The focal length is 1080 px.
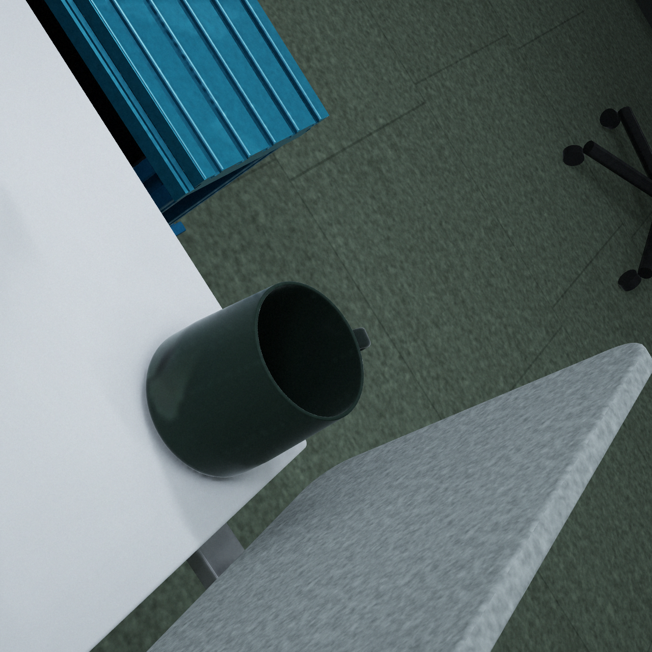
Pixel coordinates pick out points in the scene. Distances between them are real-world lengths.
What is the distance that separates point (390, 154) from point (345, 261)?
1.201ft

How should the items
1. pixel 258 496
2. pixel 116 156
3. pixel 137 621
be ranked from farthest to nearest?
pixel 258 496, pixel 137 621, pixel 116 156

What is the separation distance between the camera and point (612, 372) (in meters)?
0.683

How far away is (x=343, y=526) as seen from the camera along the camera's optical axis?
72.0 cm

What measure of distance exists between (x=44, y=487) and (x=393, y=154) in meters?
1.686

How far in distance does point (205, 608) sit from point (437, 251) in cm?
161.6

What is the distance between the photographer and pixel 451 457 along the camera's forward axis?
2.366ft

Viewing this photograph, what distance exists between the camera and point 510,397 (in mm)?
771

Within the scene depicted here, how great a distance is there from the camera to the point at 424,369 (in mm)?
2086

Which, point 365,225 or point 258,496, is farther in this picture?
point 365,225

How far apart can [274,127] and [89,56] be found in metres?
0.189

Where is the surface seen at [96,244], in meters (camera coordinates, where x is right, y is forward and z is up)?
(-0.176, 0.832, 0.062)

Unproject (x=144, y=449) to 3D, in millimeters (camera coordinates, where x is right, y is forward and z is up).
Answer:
(-132, 790, -90)

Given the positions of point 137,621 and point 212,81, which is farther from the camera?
point 137,621

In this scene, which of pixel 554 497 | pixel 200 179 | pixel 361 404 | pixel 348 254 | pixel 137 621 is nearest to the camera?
pixel 554 497

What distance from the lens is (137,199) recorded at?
88.2cm

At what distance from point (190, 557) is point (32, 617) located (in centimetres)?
17.2

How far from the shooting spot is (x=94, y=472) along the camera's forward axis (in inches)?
29.60

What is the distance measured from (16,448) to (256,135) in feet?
1.406

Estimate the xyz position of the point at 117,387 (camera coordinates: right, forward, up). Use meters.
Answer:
(-0.153, 0.794, -0.045)

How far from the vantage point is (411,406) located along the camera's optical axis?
2013 mm

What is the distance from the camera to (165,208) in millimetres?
1027

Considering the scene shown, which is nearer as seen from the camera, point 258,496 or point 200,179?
point 200,179
